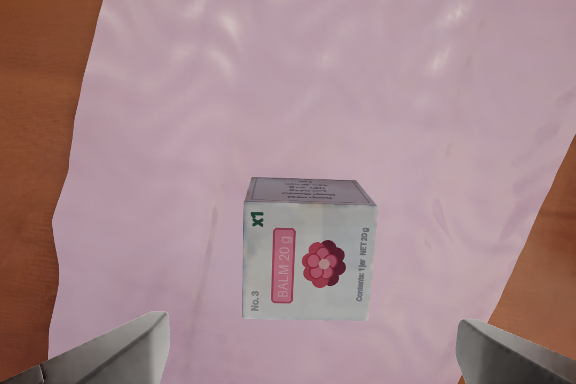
> What lateral offset do the fingertips have to make up to be aligned with the small white box located at x=326, y=219, in centimetres?
right 0.7 cm
> The spot at pixel x=62, y=47: offset from the fingertips, in the hand frame, in centimetres?
left 9.5 cm; up 7.9 cm; forward 8.5 cm
> Distance of the small white box located at x=326, y=219 from the lens, in centimetres?
14.7 cm
> In the picture from the camera on the wrist, what's the up/down difference between the small white box located at x=326, y=219 and the gripper's direction line, in centimetres?
up 1.9 cm
